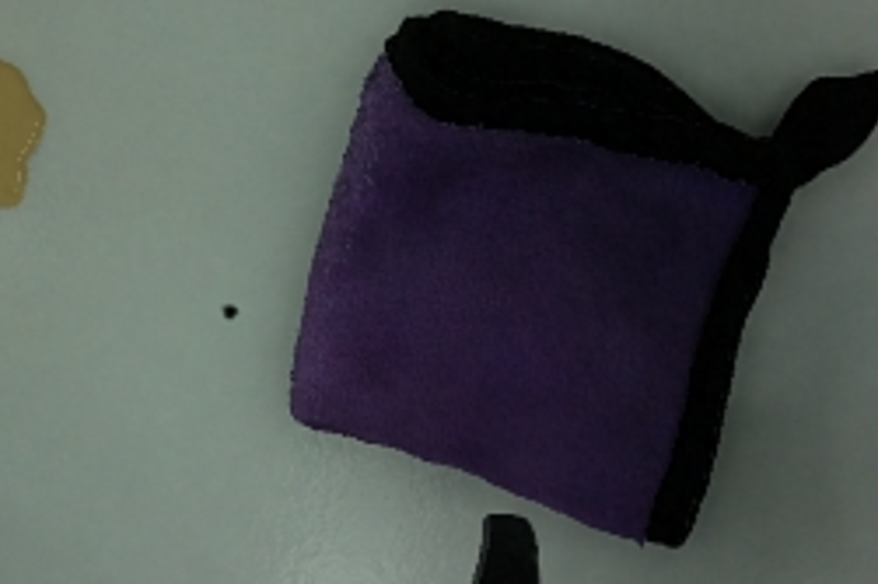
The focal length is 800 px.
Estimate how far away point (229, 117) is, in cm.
21.5
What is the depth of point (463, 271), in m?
0.198
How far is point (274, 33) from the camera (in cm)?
21.3
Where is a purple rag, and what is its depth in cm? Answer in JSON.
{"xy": [494, 253], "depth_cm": 19.7}
